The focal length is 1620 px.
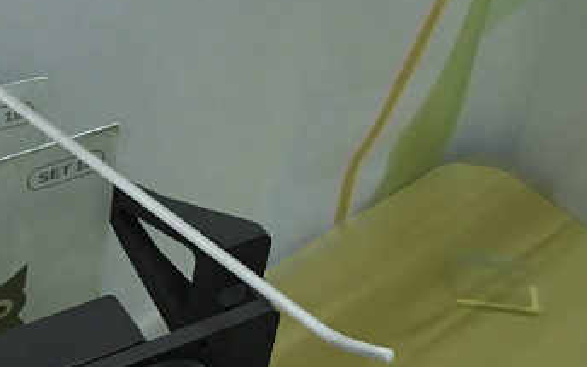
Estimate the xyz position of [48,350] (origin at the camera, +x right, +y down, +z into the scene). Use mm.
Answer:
(-75, 52, 496)

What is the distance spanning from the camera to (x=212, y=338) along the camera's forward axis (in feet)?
1.683

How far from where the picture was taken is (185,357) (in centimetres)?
51.1

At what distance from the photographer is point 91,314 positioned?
1.662 feet

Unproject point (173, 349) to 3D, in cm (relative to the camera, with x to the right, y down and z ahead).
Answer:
(-3.7, 5.2, 50.4)

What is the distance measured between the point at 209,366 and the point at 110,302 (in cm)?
3.9

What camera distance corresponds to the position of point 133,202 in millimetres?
578

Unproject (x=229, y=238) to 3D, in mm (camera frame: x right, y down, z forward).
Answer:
(-21, 18, 541)

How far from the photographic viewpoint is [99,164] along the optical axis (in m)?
0.514

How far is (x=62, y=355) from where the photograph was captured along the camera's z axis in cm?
49.5

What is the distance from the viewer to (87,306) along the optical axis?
50.9 centimetres

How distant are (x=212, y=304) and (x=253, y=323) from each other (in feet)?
0.125

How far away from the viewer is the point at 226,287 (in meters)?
0.553

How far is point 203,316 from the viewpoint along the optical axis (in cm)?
56.4

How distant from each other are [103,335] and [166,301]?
82mm
